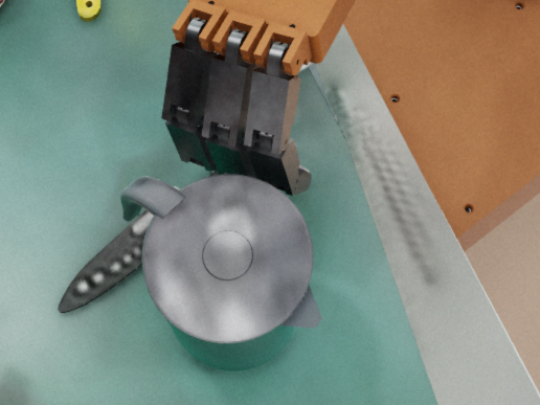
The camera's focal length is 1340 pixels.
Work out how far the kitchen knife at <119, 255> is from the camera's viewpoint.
49.4 inches

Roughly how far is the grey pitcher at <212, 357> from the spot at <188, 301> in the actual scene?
4.3 inches

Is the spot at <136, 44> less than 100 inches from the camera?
yep

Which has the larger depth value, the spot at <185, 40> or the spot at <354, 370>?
the spot at <354, 370>

